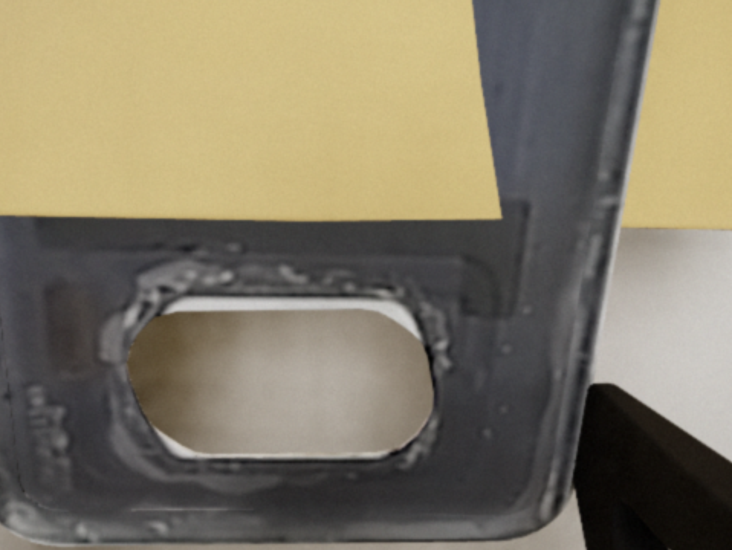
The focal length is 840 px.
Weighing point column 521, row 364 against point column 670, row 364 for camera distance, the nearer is point column 521, row 364.
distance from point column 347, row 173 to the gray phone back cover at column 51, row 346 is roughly 4 centimeters
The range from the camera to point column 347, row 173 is 10 centimeters.
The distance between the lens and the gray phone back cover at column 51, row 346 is 10 centimeters.
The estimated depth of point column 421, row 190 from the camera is 10 centimeters.
